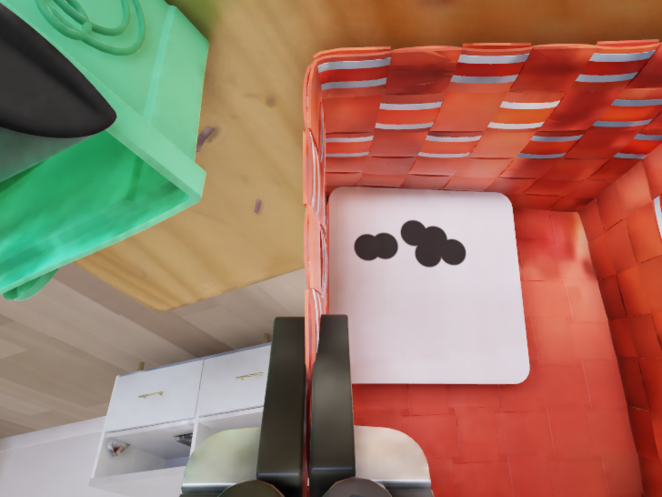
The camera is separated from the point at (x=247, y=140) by 18 centimeters.
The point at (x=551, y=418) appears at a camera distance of 18 centimeters.
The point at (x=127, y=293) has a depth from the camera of 26 centimeters.
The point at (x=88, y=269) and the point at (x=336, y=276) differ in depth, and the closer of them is the point at (x=336, y=276).
